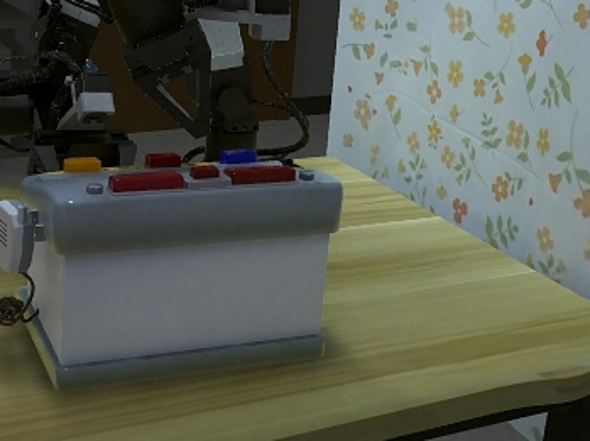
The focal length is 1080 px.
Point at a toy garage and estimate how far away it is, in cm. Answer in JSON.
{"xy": [98, 257], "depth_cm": 80.0}
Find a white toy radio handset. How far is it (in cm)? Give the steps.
Pixel: (17, 234)
Opposite edges: (15, 199), (15, 273)
Size in the image = 273 - 199 = 74 px
Actual size ≈ 5.6 cm
Depth = focal length · actual size / size in the image = 1080 · 5.6 / 74 = 81.7 cm
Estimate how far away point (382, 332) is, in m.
0.95
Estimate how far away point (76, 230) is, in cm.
77.6
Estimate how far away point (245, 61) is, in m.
1.25
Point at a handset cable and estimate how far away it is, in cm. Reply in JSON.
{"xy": [14, 310], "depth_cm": 86.5}
